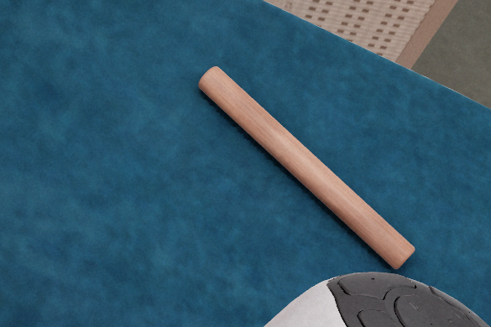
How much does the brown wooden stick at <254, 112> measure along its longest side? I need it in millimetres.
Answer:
234 millimetres
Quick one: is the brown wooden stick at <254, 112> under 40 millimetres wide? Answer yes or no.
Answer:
Yes
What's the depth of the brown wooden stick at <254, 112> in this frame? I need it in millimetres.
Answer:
813 millimetres
